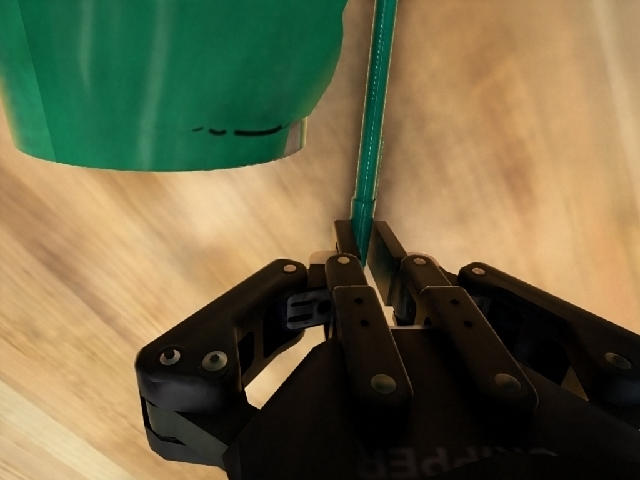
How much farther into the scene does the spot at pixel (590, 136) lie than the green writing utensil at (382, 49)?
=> 35 mm.
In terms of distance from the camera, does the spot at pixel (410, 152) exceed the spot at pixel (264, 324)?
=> Yes.
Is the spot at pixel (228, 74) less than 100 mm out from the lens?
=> Yes.
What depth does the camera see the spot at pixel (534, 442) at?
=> 71 mm.
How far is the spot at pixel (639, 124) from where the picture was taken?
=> 166 mm.
